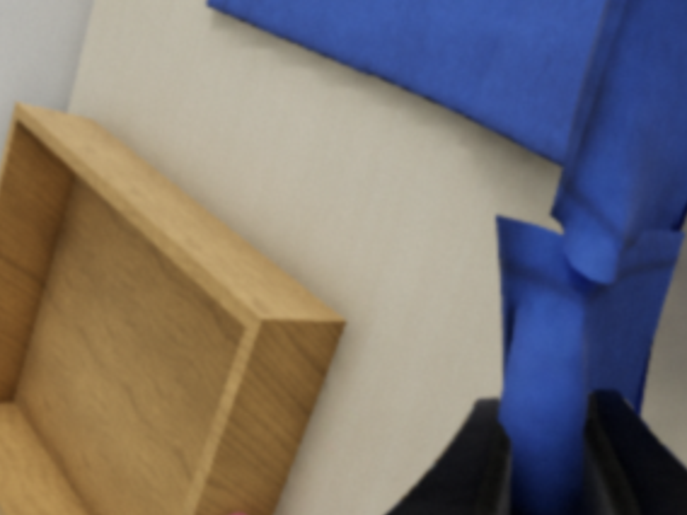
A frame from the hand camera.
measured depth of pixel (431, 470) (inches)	3.6
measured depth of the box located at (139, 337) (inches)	18.5
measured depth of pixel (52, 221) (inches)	21.6
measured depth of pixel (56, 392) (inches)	21.3
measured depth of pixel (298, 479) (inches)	14.2
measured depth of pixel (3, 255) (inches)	21.3
